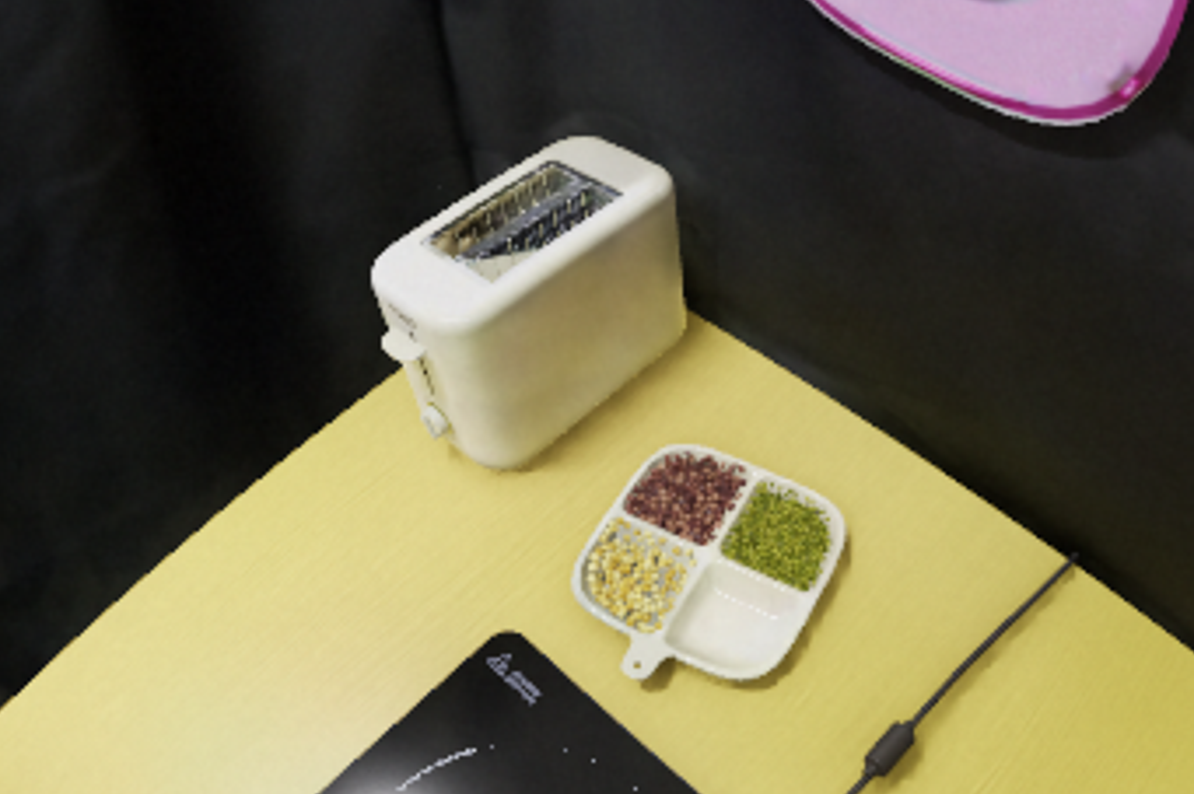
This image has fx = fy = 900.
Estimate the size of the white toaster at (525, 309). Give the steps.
Real span: about 24.3 cm
Edges: (410, 384), (675, 214)
Apparent span = sqrt((675 - 410)^2 + (384 - 214)^2) = 315 px
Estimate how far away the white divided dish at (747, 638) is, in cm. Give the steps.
Real span: about 16.6 cm
Edges: (602, 518), (801, 627)
Apparent span = sqrt((801 - 602)^2 + (627 - 518)^2) = 227 px
Depth = focal length * real span / apparent span = 900 * 16.6 / 227 = 65.8 cm
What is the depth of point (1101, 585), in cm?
62.1
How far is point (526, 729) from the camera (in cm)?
53.8
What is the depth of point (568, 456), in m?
0.717
